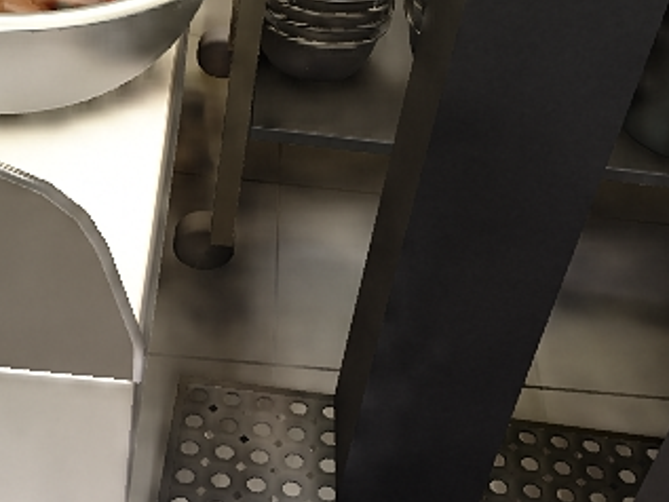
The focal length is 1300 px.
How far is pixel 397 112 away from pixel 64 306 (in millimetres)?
1088

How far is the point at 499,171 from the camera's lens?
99.4 cm

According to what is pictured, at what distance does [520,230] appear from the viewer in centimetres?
103.7

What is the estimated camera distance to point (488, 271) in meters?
1.067

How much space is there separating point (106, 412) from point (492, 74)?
2.026 feet

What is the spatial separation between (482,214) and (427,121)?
90 millimetres

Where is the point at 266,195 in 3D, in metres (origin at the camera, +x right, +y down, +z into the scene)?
(-0.084, -0.070, 1.626)

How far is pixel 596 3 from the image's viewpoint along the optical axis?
0.888m

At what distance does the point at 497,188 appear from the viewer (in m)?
1.005

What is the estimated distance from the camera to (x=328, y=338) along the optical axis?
57.74 inches

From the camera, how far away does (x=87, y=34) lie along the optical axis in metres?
0.386

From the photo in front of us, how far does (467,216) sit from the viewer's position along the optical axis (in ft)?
3.363

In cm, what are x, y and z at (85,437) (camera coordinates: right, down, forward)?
(-7.0, 5.3, 37.2)

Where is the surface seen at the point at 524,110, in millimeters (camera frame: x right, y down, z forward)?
(141, -104, 953)

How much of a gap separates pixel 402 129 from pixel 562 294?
53.9 cm

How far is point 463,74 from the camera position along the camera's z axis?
3.050ft

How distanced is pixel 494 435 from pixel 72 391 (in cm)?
89.7
